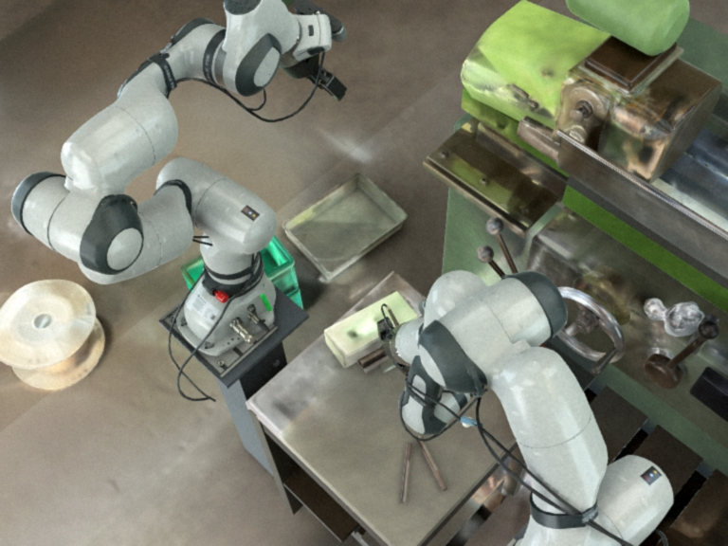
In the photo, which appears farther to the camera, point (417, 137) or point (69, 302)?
point (417, 137)

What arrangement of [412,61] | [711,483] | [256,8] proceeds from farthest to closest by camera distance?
[412,61] → [711,483] → [256,8]

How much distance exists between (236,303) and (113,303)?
3.981 ft

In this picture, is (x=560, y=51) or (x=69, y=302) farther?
(x=69, y=302)

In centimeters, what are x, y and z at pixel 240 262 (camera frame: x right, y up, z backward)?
(-24.2, 2.1, -162.1)

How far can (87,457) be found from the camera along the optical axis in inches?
97.97

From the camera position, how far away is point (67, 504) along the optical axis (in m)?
2.412

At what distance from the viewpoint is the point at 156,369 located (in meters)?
2.641

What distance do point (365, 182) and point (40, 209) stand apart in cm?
180.3

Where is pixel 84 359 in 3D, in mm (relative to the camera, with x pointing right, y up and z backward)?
(-894, -278, -2655)

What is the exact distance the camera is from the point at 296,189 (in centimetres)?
301.9

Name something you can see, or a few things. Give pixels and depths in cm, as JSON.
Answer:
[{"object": "shallow rectangular tray", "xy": [360, 224], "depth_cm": 291.9}, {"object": "control lever", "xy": [664, 371], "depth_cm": 174.8}, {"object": "machinery", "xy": [645, 129], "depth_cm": 155.8}, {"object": "spool", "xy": [41, 327], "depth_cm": 260.3}, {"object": "ball lever", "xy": [496, 226], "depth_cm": 185.0}, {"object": "handwheel", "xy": [588, 314], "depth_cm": 178.6}]

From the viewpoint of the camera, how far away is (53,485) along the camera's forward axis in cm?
244.4

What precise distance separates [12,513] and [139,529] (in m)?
0.382

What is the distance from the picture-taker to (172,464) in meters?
2.467

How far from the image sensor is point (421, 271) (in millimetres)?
2808

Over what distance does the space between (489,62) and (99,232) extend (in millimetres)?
965

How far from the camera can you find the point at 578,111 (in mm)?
1599
